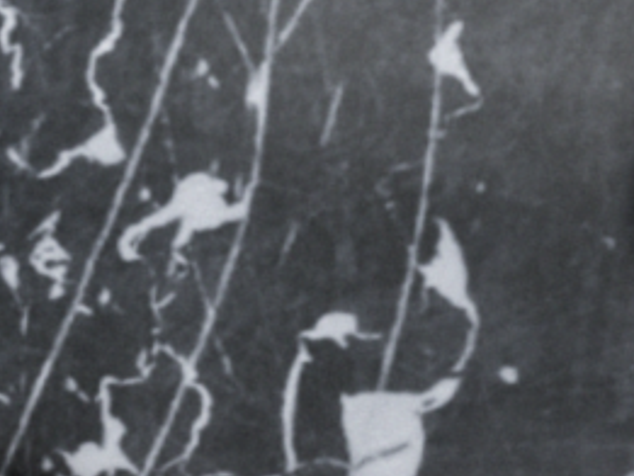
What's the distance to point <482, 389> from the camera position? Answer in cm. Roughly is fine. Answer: 30 centimetres
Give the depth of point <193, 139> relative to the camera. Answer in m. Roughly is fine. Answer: 0.30 metres
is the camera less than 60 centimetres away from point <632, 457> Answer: yep
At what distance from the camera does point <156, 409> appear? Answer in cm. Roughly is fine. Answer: 31 centimetres
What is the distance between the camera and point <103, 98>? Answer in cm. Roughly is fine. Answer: 30 centimetres
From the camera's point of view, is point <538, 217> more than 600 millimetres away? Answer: nope
